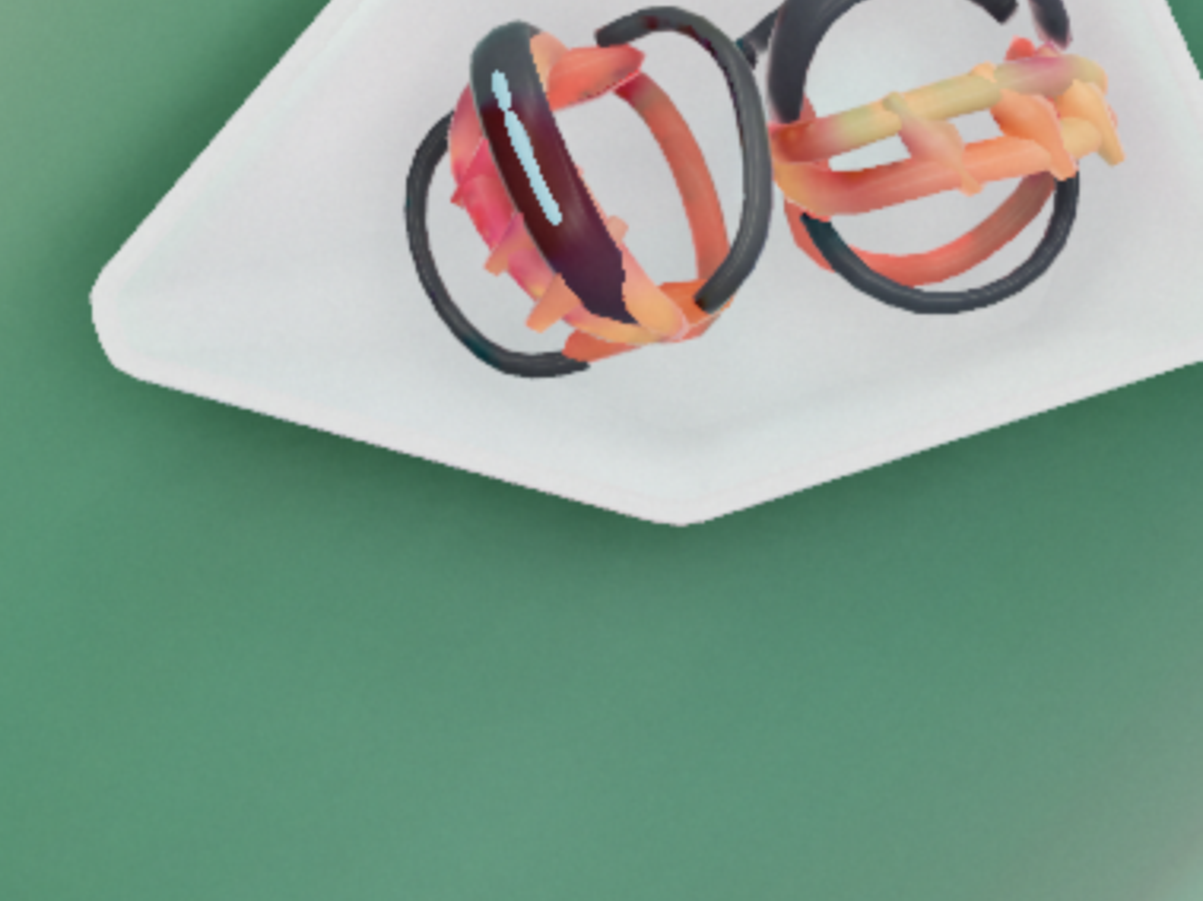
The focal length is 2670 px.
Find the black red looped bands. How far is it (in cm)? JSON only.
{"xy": [512, 118], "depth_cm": 29.5}
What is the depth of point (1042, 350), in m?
0.320
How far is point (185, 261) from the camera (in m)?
0.304
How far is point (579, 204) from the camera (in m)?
0.293
